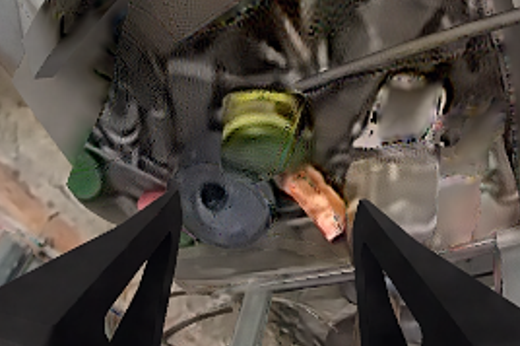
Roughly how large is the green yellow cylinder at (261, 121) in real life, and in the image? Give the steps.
Real size ≈ 5.2 cm
Edges: (258, 182), (264, 81)
Apparent size = √((264 - 258)² + (182 - 81)²) = 101 px
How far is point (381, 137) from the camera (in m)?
0.20
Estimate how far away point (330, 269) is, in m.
0.31
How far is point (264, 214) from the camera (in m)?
0.22
